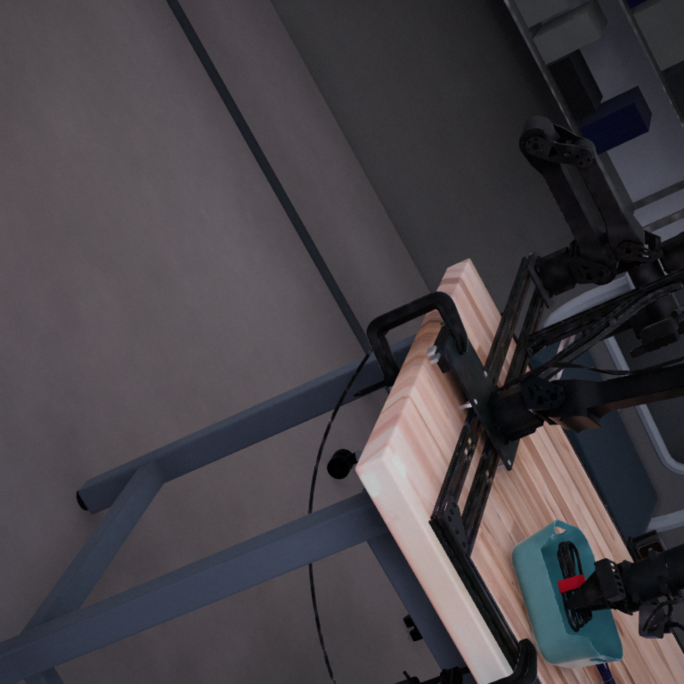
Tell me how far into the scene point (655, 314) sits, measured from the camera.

10.5 ft

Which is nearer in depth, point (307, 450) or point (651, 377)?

Point (651, 377)

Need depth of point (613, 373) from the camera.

8.5 ft

